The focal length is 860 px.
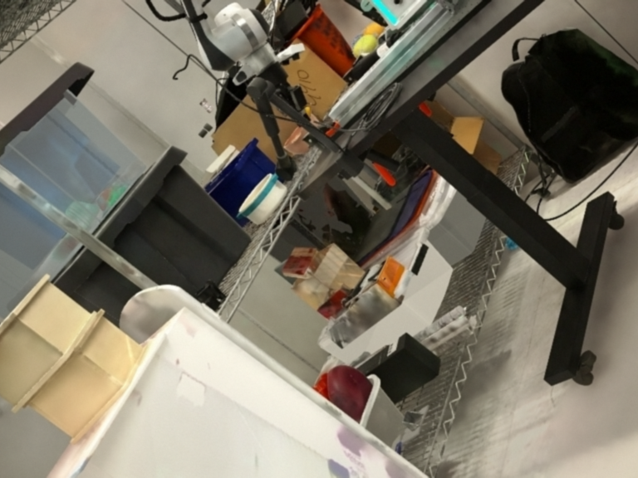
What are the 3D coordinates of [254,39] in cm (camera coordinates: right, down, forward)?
(-15.8, -49.1, 212.7)

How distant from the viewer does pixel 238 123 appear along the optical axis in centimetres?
257.0

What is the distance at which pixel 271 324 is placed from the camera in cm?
332.2

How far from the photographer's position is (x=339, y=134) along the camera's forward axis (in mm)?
1833

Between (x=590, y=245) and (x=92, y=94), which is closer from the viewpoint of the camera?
(x=590, y=245)

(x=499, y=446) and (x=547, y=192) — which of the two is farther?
(x=547, y=192)

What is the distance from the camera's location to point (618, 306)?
201.4cm

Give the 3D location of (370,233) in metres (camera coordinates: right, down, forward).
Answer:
(0.166, -0.017, 2.749)

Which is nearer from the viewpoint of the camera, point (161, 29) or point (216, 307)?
point (216, 307)

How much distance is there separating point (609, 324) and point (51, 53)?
234.2 centimetres

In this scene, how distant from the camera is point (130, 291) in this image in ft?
6.09

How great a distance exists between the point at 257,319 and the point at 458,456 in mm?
1305

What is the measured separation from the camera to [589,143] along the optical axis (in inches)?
100.20

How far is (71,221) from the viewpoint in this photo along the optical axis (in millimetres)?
1703

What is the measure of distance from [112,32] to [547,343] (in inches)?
76.93

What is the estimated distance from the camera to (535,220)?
2001 millimetres

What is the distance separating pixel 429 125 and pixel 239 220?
64.9 centimetres
